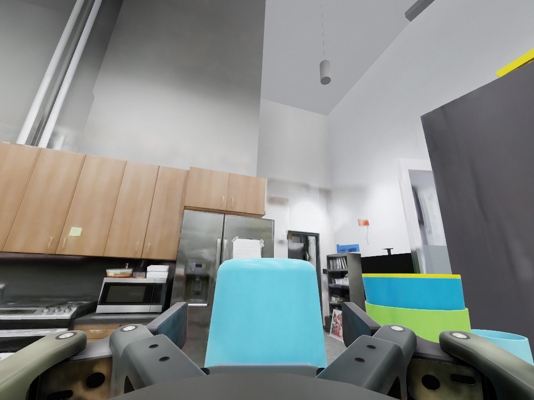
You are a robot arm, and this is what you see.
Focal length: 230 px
Along where the gripper points, the separation between its tips and the blue cup @ (431, 293) is 6.0 cm.
Measured in the wrist cam image, the spot at (459, 324)'s vertical distance from the end effector's aim line is 2.8 cm down.
To be level with the spot at (459, 303), the gripper must still advance 6.4 cm.
The sideways correction needed to align the end effector with the blue cup @ (431, 293) is 14.4 cm to the right.
The TCP must translate sideways to align with the spot at (459, 324), by 16.4 cm to the right.
